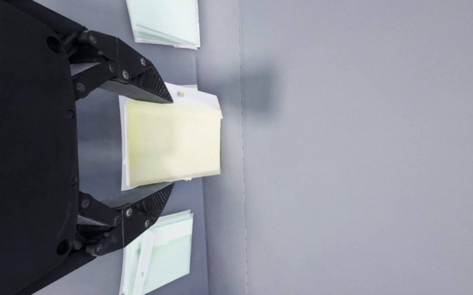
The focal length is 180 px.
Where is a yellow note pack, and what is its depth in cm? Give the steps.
Position in the image: (165, 149)
Opposite edges: (122, 137), (220, 134)
Size in pixels = √((220 - 122)² + (137 - 134)²) = 98 px
Real size ≈ 10.4 cm
Depth = focal length · real size / size in pixels = 180 · 10.4 / 98 = 19.1 cm
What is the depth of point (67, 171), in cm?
6.5
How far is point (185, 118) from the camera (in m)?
0.20
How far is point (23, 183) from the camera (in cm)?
5.2
